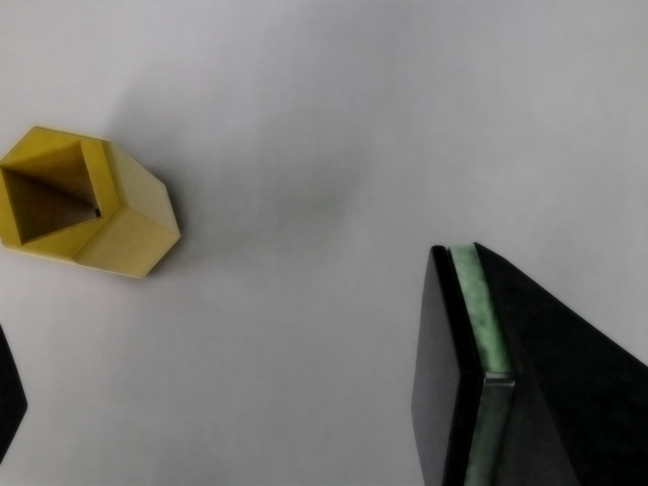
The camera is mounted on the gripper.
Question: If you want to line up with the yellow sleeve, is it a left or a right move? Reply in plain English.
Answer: Pretty sure it's left.

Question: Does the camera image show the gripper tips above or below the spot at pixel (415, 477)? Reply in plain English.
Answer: In the camera image, the gripper tips are above the spot at pixel (415, 477).

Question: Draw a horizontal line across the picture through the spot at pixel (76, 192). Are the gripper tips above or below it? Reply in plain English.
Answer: In the picture, the gripper tips are below the spot at pixel (76, 192).

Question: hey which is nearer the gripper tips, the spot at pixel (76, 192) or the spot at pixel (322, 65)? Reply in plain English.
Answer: The spot at pixel (76, 192) is nearer.

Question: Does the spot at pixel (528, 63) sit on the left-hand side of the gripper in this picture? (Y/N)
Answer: N

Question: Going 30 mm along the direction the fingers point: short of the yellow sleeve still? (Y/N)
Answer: Y

